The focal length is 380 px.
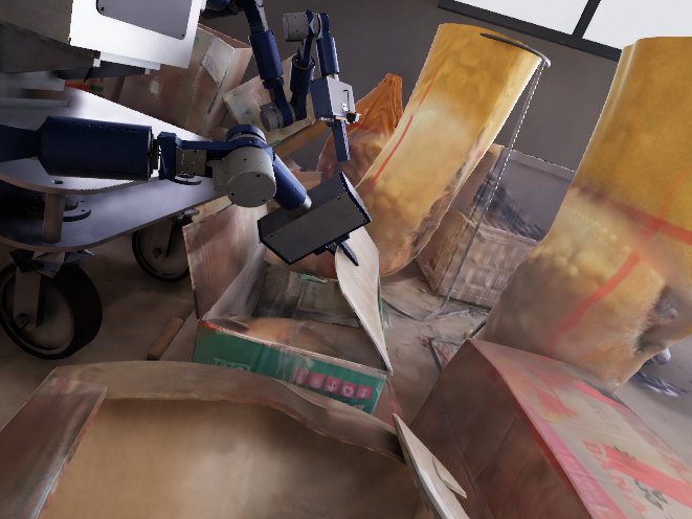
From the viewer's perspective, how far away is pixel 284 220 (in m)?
0.551

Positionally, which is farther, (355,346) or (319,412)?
(355,346)

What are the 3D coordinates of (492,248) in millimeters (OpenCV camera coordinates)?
(504, -56, 1338)

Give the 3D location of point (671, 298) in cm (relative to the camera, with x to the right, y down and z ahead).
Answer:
(54.0, 5.5, 66.2)

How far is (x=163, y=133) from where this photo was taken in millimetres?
379

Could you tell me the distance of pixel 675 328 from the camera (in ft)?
2.243

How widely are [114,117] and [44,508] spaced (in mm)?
815

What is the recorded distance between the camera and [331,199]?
0.529 meters

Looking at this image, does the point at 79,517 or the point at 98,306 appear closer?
the point at 79,517

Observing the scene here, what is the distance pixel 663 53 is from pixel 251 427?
2.739ft

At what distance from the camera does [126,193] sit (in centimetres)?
68.1

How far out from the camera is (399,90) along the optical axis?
56.46 inches

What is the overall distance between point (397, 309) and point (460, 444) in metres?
0.583

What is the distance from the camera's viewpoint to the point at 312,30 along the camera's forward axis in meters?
0.775

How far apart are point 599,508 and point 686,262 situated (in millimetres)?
439

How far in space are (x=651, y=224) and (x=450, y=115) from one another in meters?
0.584

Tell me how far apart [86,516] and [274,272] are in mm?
577

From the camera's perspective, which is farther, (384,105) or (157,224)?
(384,105)

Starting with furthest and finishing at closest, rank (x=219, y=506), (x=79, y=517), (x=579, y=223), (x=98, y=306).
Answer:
(x=579, y=223) → (x=98, y=306) → (x=219, y=506) → (x=79, y=517)

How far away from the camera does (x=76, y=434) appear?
0.274 meters

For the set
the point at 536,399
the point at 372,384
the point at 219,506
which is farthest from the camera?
the point at 536,399

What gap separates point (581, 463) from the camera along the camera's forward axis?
1.595ft

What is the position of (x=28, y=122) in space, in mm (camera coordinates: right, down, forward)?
(-541, -237, 596)
